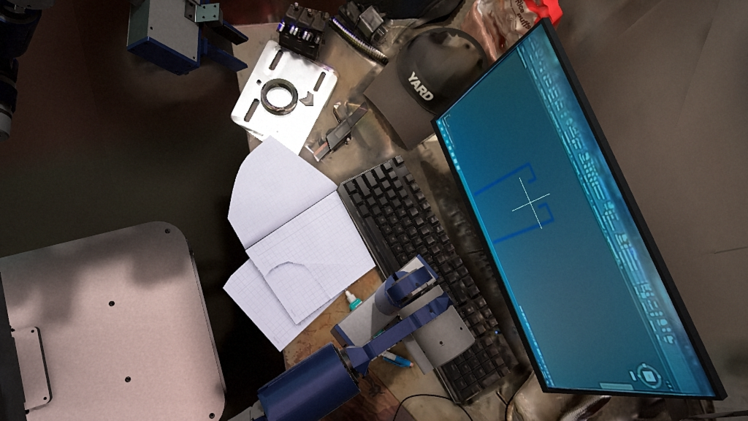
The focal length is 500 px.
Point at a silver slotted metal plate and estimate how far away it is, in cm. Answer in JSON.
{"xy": [305, 76], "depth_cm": 95.6}
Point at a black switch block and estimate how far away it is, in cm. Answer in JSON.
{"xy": [302, 33], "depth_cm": 92.8}
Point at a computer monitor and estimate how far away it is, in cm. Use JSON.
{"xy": [561, 207], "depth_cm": 67.8}
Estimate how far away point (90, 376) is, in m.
1.123
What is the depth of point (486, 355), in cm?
87.4
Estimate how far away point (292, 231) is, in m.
0.878
